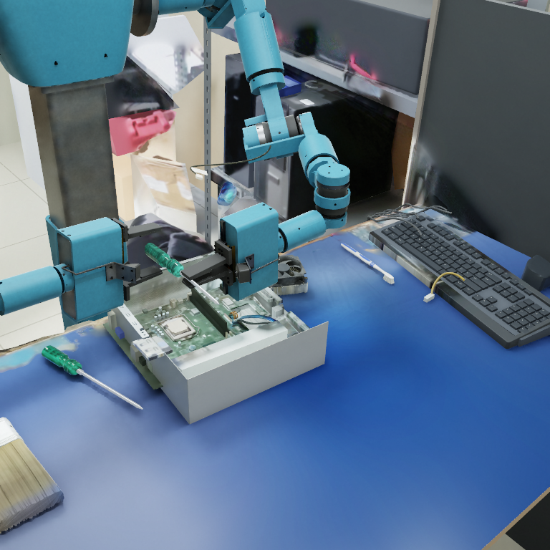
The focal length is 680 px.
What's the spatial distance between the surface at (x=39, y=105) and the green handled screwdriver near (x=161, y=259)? 0.53 m
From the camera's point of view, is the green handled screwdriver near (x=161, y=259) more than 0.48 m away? yep
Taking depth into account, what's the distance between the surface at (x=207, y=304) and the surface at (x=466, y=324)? 0.50 m
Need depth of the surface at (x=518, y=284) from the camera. 1.37 m
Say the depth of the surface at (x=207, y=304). 1.25 m
